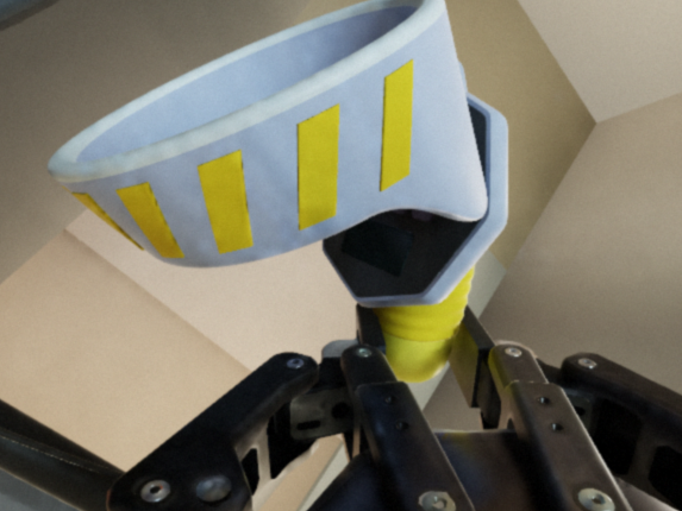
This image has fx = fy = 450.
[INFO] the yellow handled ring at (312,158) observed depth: 7.1 centimeters.
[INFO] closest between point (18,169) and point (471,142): Point (471,142).
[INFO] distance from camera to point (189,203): 7.4 centimeters.
